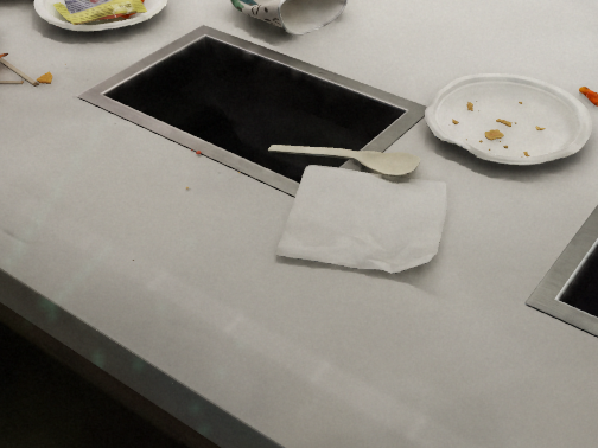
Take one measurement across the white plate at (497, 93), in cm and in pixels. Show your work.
True size ≈ 14.7 cm
Edge pixels: (426, 109), (592, 128)
Size in pixels = √((592 − 426)² + (128 − 109)²) = 167 px
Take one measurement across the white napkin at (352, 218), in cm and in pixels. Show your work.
True size ≈ 12.2 cm
Edge pixels: (290, 210), (442, 230)
Size in pixels = √((442 − 290)² + (230 − 210)²) = 153 px
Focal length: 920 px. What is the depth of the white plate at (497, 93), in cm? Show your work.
Distance from the camera = focal length × true size ÷ size in pixels = 920 × 14.7 ÷ 167 = 81.0 cm
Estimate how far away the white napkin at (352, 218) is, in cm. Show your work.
Distance from the camera = focal length × true size ÷ size in pixels = 920 × 12.2 ÷ 153 = 73.4 cm
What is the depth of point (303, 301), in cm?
66.2
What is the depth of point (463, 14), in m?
1.039
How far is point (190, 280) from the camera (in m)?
0.681
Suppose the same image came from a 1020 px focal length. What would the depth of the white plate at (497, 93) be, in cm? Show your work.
Distance from the camera = focal length × true size ÷ size in pixels = 1020 × 14.7 ÷ 167 = 89.8 cm
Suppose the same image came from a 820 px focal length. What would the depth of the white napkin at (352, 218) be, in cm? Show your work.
Distance from the camera = focal length × true size ÷ size in pixels = 820 × 12.2 ÷ 153 = 65.4 cm
